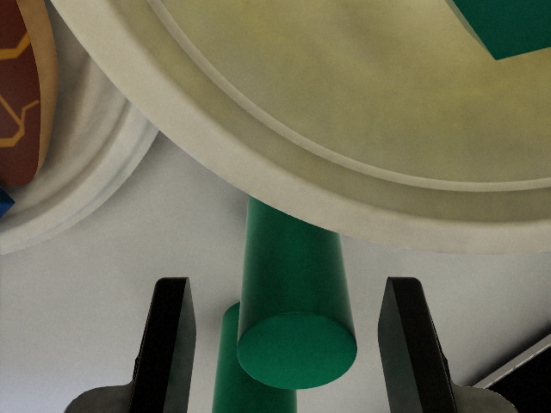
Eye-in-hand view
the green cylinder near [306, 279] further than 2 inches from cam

Yep.

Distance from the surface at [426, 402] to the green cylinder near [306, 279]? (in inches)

I get 1.6 inches.

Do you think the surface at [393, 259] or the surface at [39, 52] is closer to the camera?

The surface at [39, 52] is nearer the lens.

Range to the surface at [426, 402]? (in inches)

3.6 inches, roughly.

